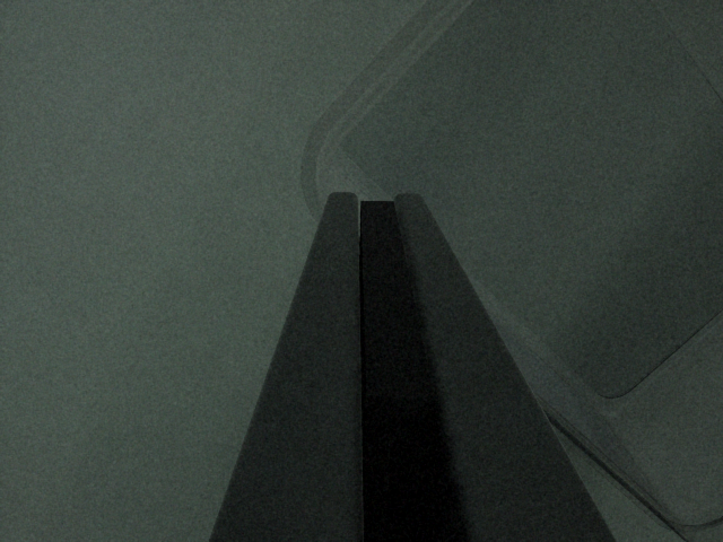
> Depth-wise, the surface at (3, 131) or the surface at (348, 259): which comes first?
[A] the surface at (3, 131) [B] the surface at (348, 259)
B
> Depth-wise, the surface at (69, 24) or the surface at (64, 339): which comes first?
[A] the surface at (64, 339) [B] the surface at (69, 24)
B
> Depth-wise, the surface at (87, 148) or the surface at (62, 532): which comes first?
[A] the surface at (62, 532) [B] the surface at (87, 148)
B
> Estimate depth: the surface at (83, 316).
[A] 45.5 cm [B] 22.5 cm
B
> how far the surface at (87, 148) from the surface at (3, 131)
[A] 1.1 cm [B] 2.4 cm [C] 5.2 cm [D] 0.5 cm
B
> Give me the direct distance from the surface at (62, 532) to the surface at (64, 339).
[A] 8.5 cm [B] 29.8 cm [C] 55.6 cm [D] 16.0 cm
A
